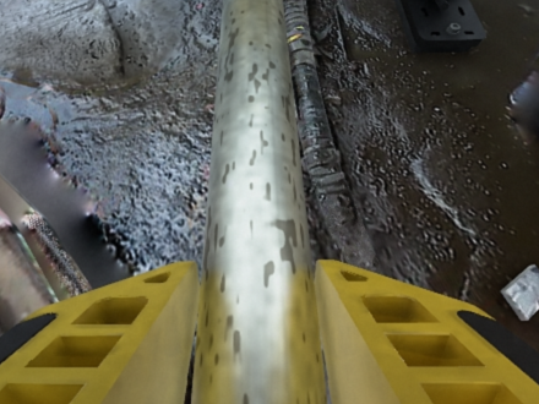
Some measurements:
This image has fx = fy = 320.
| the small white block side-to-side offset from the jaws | 19.6cm right |
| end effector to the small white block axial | 10.4cm |
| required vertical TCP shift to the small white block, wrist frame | 11.8cm down |
